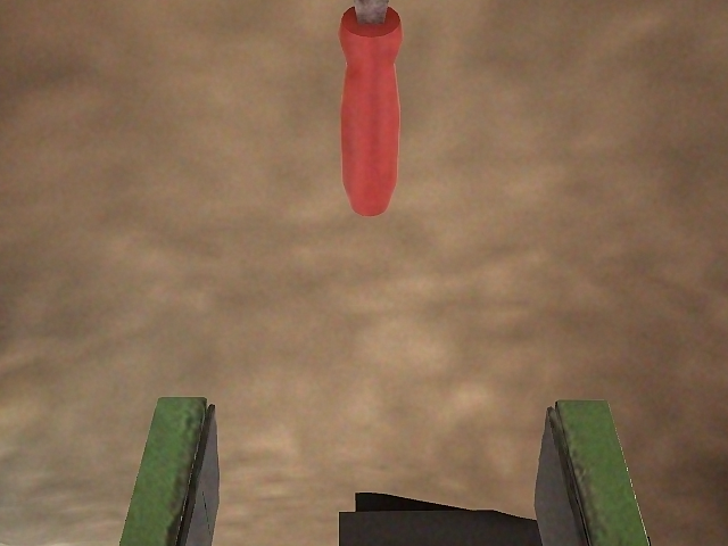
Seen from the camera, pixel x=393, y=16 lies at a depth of 20.8 cm.
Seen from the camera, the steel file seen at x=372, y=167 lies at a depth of 23.4 cm.
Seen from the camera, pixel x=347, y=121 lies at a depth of 22.5 cm.
